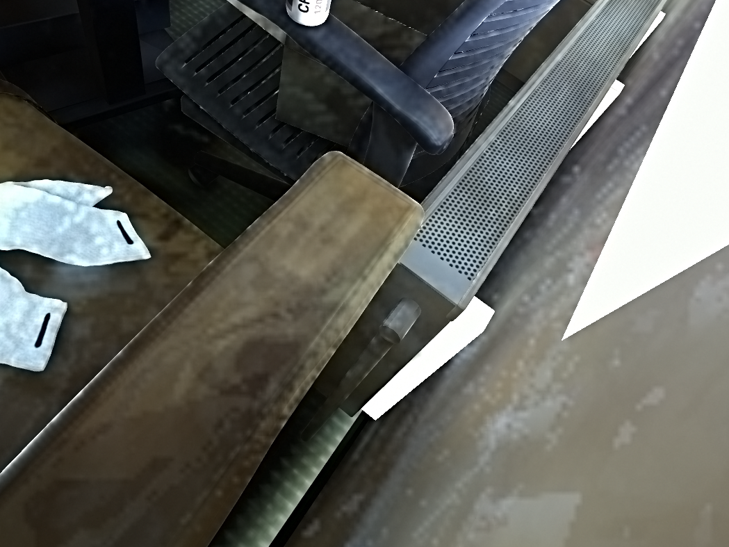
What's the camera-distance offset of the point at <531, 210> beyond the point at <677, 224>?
0.442 metres
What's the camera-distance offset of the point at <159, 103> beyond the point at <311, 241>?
0.902 metres
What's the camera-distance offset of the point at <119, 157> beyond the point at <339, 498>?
0.555 metres
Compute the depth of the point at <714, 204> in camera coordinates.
0.391 metres
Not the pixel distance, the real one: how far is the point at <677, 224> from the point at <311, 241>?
0.265 metres
